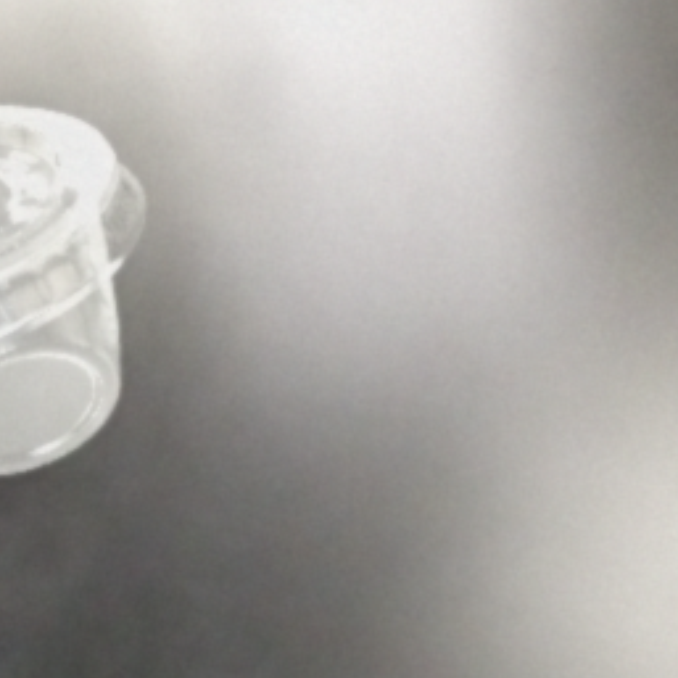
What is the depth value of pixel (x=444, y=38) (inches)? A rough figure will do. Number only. 9
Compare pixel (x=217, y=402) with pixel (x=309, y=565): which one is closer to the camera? pixel (x=309, y=565)
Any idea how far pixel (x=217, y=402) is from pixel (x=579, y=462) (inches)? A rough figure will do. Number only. 2
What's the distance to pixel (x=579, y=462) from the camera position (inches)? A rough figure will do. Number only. 5
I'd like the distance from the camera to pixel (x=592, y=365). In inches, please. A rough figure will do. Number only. 6
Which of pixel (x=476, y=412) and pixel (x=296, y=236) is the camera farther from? pixel (x=296, y=236)
